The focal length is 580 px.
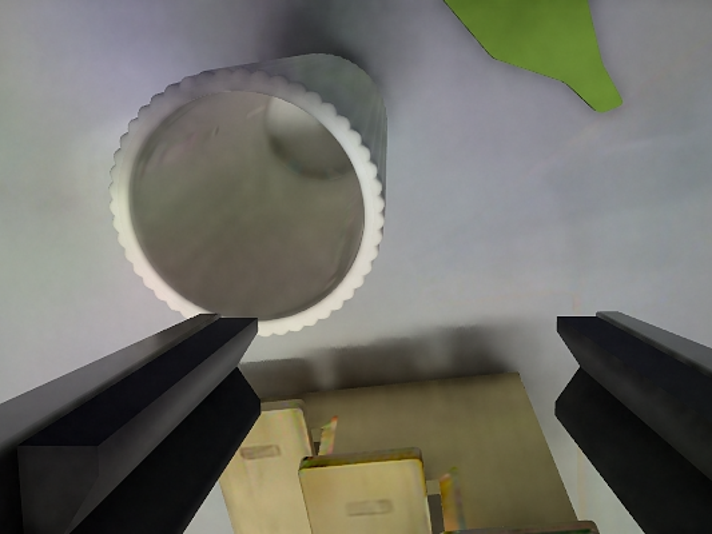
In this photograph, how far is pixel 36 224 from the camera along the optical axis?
38.2 cm

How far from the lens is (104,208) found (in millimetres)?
375

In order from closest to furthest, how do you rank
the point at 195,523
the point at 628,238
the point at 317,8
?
the point at 317,8 → the point at 628,238 → the point at 195,523

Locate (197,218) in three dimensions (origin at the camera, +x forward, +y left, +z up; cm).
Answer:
(20.8, 5.7, 1.7)

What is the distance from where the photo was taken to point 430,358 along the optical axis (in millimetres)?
402

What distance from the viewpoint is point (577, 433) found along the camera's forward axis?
0.097m

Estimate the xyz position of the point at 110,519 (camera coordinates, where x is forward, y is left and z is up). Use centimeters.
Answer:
(6.1, 2.6, -2.7)

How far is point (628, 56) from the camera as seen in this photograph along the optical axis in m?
0.326

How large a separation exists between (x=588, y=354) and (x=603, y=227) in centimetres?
29.8

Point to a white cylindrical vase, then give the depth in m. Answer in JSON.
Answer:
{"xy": [293, 218], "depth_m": 0.271}

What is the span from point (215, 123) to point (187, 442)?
0.171 metres

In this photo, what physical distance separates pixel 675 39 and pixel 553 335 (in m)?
0.191

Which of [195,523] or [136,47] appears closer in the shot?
[136,47]

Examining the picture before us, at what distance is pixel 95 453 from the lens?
0.172ft

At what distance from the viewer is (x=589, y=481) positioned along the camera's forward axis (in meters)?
0.432

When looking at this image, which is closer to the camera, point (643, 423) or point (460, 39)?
point (643, 423)

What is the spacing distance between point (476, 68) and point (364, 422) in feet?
0.742

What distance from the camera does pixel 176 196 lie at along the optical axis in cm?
19.7
